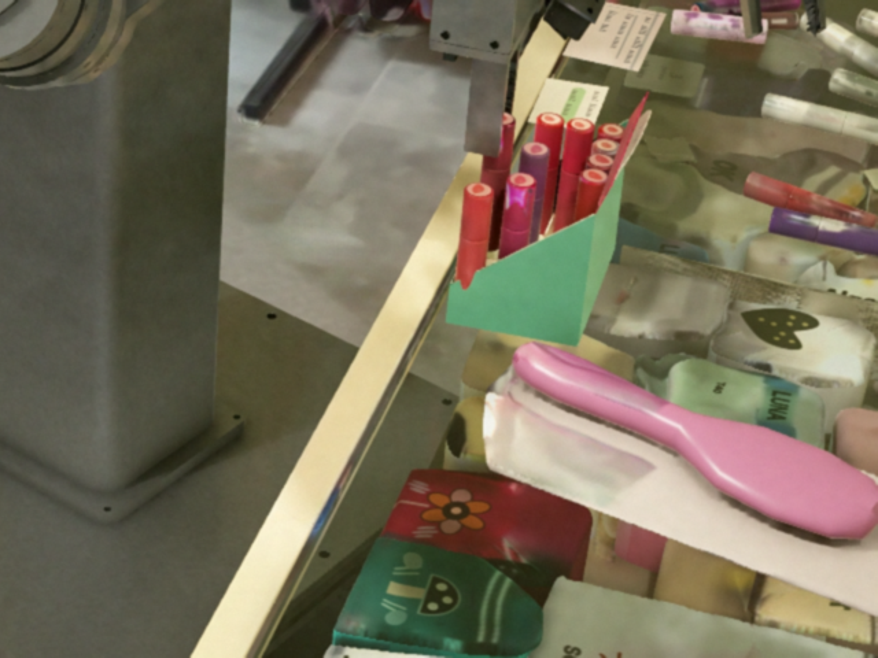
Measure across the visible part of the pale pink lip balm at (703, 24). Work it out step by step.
Actual size ≈ 4.8 cm
Opposite edges: (672, 21), (739, 28)
Apparent size = sqrt((739 - 672)^2 + (28 - 21)^2) = 67 px
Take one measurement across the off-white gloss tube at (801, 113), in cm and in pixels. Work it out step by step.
Actual size ≈ 5.5 cm
Opposite edges: (762, 104), (843, 123)
Apparent size = sqrt((843 - 762)^2 + (123 - 104)^2) = 83 px
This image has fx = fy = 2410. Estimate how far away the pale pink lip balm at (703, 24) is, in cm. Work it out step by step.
Depth = focal length * actual size / apparent size = 2410 * 4.8 / 67 = 172.7 cm
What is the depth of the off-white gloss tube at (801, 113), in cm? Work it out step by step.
Depth = focal length * actual size / apparent size = 2410 * 5.5 / 83 = 159.7 cm
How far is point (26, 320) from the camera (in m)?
1.97
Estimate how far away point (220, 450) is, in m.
2.09
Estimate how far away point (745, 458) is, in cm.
127.7
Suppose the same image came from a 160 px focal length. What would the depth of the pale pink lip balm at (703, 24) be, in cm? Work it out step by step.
Depth = focal length * actual size / apparent size = 160 * 4.8 / 67 = 11.5 cm
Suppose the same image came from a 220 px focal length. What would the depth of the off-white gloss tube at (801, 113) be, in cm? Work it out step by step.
Depth = focal length * actual size / apparent size = 220 * 5.5 / 83 = 14.6 cm
